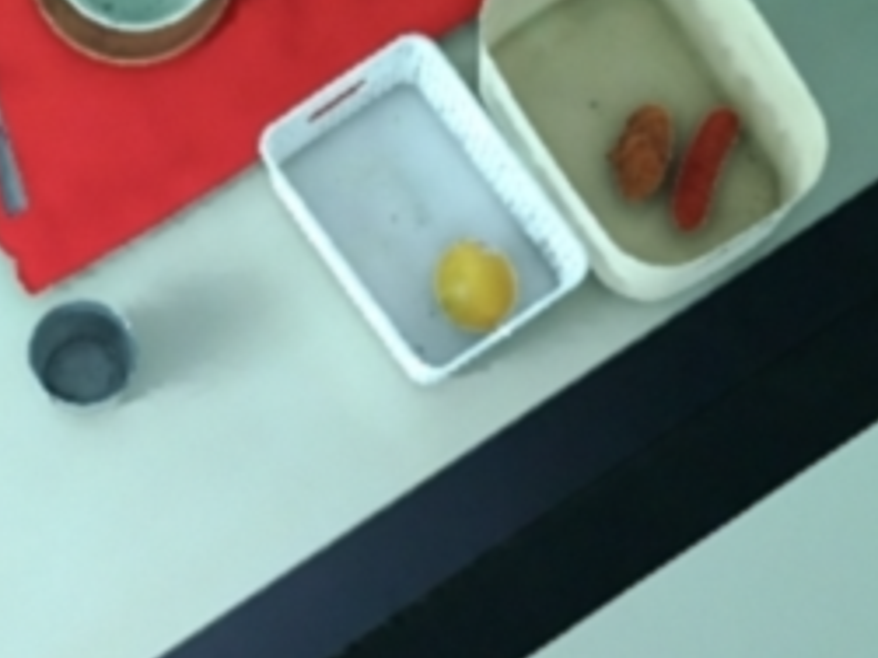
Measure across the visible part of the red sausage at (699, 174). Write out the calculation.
True span ~ 9.3 cm
Edges: (679, 227), (725, 108)
Apparent span = sqrt((725 - 679)**2 + (227 - 108)**2) = 128 px
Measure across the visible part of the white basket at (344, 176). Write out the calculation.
True span ~ 22.2 cm
Edges: (330, 84), (510, 330)
Apparent span = sqrt((510 - 330)**2 + (330 - 84)**2) = 305 px
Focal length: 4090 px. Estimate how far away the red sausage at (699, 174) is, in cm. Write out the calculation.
Depth = focal length * true span / apparent span = 4090 * 9.3 / 128 = 297.2 cm
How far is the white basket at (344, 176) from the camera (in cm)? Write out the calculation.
Depth = focal length * true span / apparent span = 4090 * 22.2 / 305 = 297.7 cm
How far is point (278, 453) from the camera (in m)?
2.931
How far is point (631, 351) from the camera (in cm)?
370.8
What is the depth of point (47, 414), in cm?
293.9
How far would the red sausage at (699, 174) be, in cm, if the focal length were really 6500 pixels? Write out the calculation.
Depth = focal length * true span / apparent span = 6500 * 9.3 / 128 = 472.3 cm
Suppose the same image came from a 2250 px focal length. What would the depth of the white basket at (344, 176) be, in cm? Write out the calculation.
Depth = focal length * true span / apparent span = 2250 * 22.2 / 305 = 163.8 cm
